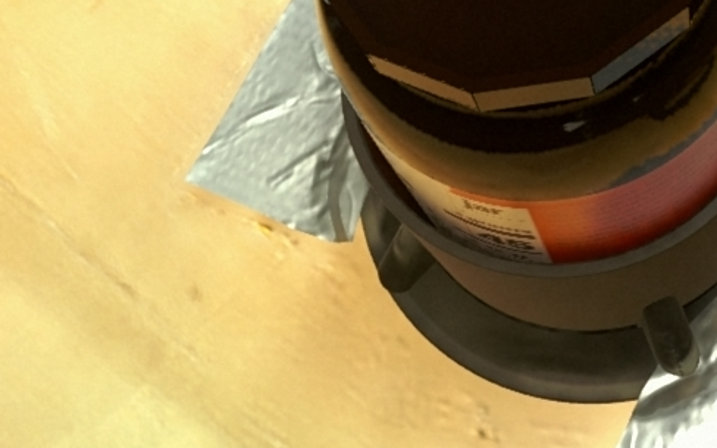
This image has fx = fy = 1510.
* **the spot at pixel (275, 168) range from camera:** 350 millimeters
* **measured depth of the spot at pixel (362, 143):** 274 millimeters
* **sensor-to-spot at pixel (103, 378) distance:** 346 millimeters
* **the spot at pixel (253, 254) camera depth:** 346 millimeters
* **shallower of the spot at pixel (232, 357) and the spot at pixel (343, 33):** the spot at pixel (343, 33)
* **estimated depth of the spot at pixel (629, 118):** 212 millimeters
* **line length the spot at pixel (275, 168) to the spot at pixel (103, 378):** 62 millimeters
